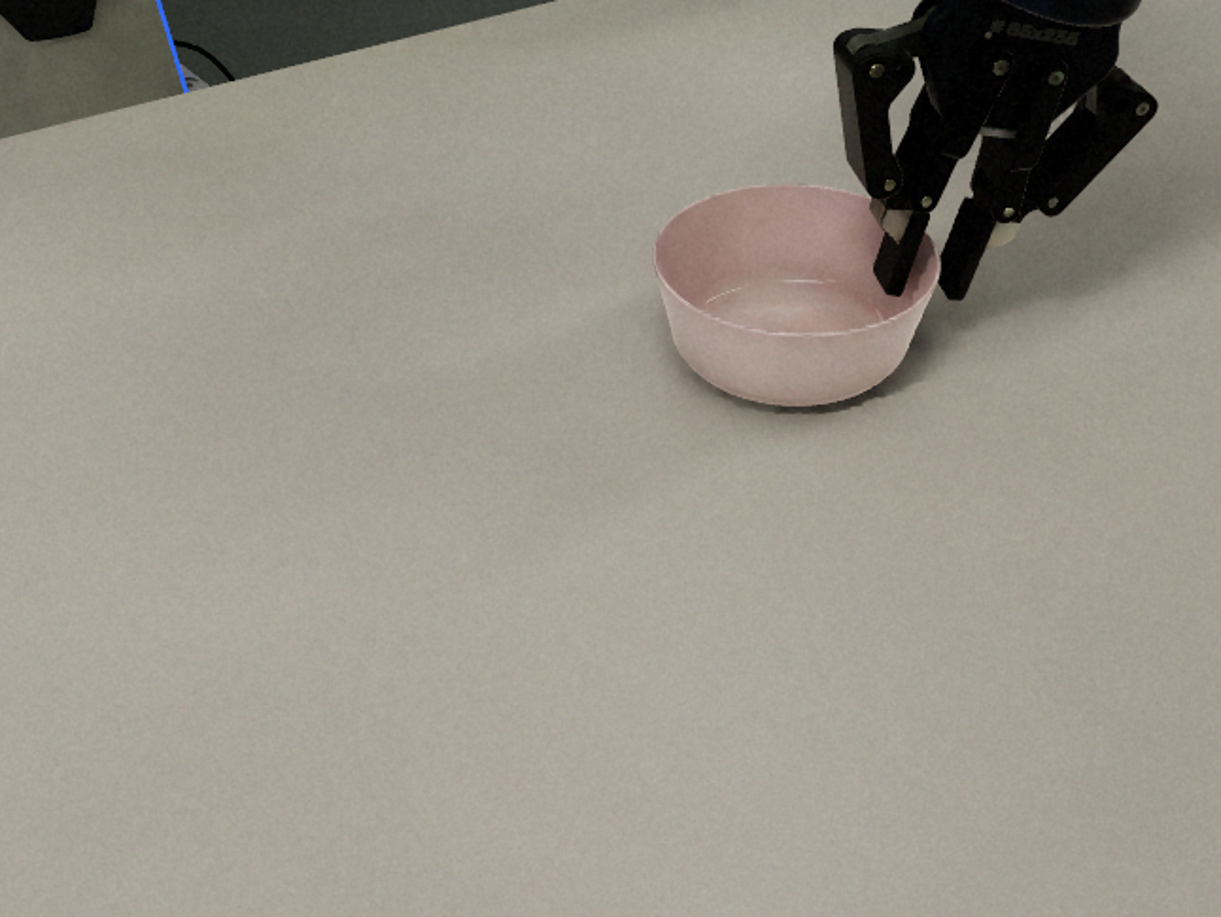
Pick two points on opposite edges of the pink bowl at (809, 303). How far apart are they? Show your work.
True span ≈ 11.3 cm
Opposite edges: (662, 294), (931, 294)
Span in the image = 931 − 662 = 269 px
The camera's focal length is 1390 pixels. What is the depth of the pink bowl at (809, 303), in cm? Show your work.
Depth = focal length × true span / span in the image = 1390 × 11.3 / 269 = 58.4 cm
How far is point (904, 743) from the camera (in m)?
0.449
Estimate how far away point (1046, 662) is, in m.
0.475
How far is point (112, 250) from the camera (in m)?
0.661
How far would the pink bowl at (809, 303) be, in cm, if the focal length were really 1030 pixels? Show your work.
Depth = focal length × true span / span in the image = 1030 × 11.3 / 269 = 43.3 cm
